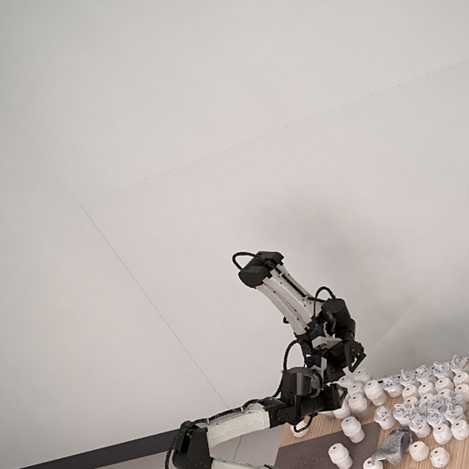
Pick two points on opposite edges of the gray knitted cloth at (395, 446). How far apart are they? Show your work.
Physical span ≈ 11.4 cm
Opposite edges: (382, 463), (410, 430)
Span in pixels = √((410 − 382)² + (463 − 430)²) = 43 px
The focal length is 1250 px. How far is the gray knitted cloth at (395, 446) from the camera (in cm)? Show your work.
Distance from the camera = focal length × physical span ÷ span in pixels = 1250 × 11.4 ÷ 43 = 331.4 cm
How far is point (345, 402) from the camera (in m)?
3.42
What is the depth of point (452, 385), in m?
3.33
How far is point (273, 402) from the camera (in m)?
3.12
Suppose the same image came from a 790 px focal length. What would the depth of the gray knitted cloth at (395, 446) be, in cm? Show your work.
Distance from the camera = focal length × physical span ÷ span in pixels = 790 × 11.4 ÷ 43 = 209.4 cm
